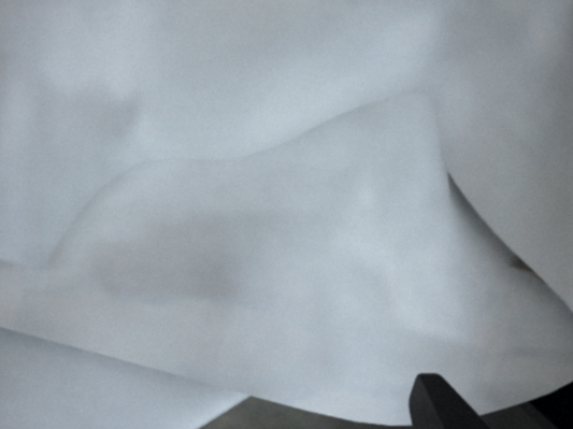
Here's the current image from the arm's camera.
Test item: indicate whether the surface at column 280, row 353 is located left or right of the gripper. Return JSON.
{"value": "right"}
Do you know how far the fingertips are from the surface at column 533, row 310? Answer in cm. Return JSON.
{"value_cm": 10.4}
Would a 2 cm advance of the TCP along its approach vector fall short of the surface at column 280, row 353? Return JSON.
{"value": true}
